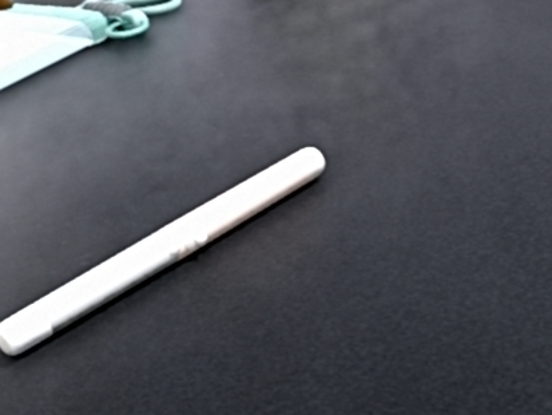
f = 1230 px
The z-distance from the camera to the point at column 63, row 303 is 38 centimeters.
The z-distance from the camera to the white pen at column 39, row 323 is 38 centimeters.
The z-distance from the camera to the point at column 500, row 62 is 52 centimeters.
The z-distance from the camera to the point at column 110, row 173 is 49 centimeters.
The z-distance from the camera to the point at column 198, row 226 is 42 centimeters.
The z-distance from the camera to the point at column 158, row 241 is 41 centimeters.
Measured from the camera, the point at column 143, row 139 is 52 centimeters away.
